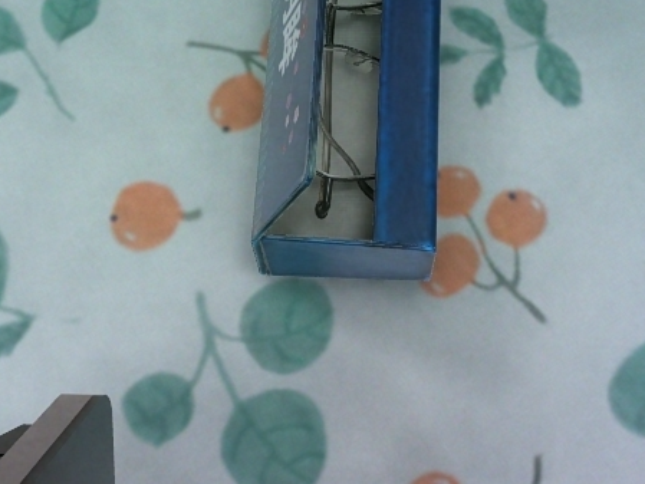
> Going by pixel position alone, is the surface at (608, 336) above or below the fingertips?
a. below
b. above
b
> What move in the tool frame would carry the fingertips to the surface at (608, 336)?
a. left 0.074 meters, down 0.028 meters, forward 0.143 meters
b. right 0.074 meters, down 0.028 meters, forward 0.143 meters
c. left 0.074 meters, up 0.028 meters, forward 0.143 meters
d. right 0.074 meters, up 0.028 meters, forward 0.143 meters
b
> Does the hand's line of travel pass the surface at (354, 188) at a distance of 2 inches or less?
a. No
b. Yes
b
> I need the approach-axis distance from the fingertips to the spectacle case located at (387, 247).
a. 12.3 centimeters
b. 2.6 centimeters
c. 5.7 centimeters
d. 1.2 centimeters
a
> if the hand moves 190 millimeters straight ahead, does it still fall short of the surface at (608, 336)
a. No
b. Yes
a
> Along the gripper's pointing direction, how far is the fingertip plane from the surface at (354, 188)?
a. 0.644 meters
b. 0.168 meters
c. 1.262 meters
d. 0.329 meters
b
